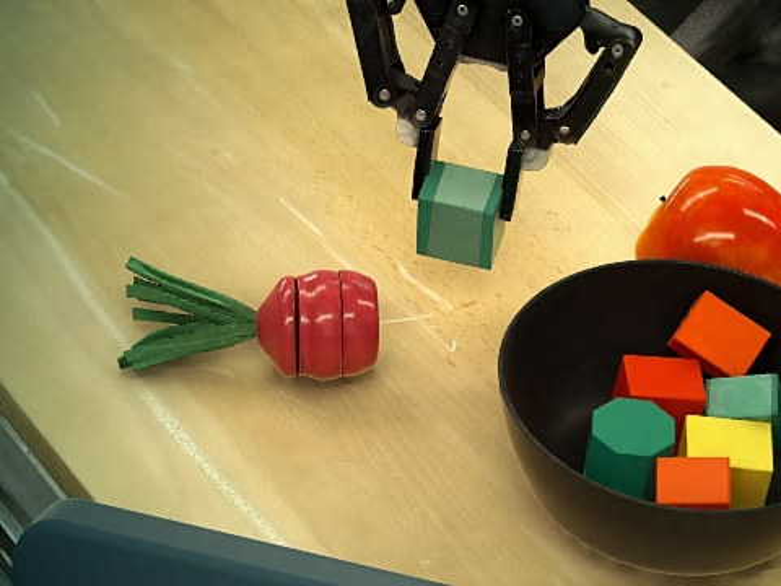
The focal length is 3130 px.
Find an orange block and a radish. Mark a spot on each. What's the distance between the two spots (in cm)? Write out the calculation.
Orange block: at (736, 349), depth ≈ 143.8 cm
Radish: at (340, 308), depth ≈ 143.4 cm
Gap across the image ≈ 18.2 cm
Depth gap = 143.8 − 143.4 = 0.4 cm
Distance = √(gap across the image² + depth gap²) = √(18.2² + 0.4²) = 18.2 cm
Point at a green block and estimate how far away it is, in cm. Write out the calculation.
Pixel: (456, 235)
Opposite edges: (450, 261), (471, 167)
Span in pixels = √((471 − 450)² + (261 − 167)²) = 96 px
True span ≈ 4.7 cm
Distance from the camera = focal length × true span / span in pixels = 3130 × 4.7 / 96 = 153.2 cm
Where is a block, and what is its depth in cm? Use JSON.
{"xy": [750, 402], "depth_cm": 142.0}
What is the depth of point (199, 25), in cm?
167.5
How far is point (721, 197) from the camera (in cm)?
148.1
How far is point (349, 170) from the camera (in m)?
1.591
